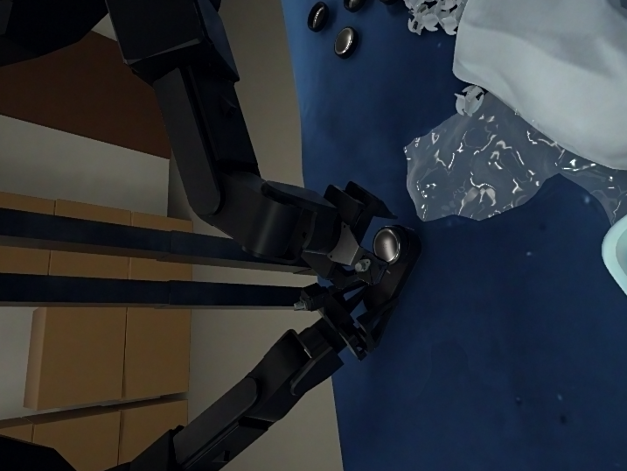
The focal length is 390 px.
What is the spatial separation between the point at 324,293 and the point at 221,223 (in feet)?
0.529

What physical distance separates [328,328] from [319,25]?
61.5 cm

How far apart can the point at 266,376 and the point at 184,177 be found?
286 millimetres

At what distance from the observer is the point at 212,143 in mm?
427

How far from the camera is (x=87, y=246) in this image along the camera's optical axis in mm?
721

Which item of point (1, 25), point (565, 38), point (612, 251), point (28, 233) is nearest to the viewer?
point (612, 251)

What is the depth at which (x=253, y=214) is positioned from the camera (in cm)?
41.1

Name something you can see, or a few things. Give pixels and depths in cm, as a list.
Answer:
- clear plastic bag (466, 166): 51.5 cm

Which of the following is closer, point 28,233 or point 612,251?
point 612,251

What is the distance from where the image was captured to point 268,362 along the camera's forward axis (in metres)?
0.560

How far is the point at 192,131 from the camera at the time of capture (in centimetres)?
42.6

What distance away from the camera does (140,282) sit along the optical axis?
0.739 metres

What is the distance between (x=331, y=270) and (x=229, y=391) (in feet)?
0.776

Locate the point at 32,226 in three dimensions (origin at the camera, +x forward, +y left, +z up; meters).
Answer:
(0.671, 0.406, 0.009)

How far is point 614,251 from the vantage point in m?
0.313

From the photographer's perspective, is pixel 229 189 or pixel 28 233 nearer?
pixel 229 189

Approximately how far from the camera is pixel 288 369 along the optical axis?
537 mm

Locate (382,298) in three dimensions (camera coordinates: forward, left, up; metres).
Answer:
(0.584, -0.110, -0.098)
